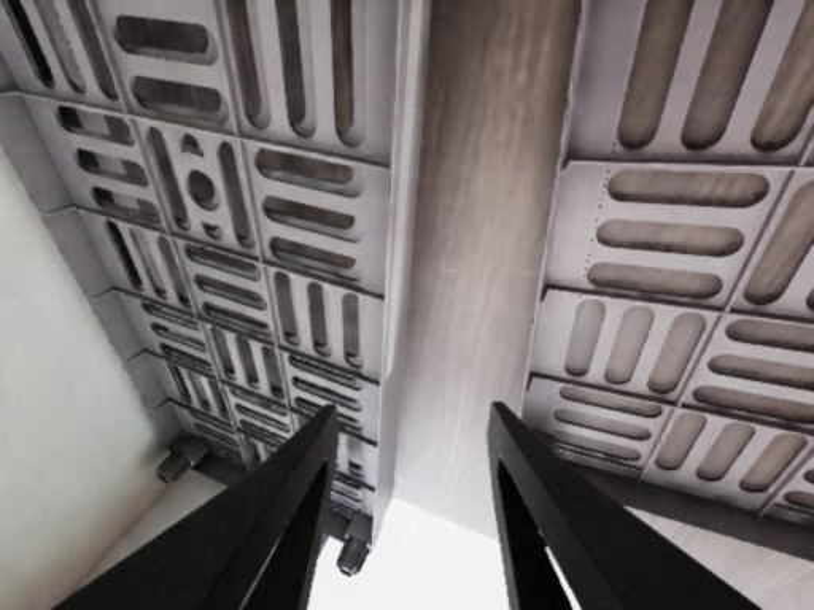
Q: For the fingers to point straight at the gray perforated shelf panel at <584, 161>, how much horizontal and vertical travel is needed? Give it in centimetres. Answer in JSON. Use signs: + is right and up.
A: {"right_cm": 6.2, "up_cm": 6.3}
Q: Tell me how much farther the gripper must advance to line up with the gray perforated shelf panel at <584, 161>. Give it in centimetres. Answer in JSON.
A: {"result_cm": 6.9}
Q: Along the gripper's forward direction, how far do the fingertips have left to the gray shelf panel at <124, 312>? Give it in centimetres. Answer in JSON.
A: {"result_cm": 13.9}
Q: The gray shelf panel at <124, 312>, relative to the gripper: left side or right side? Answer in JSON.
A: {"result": "left"}
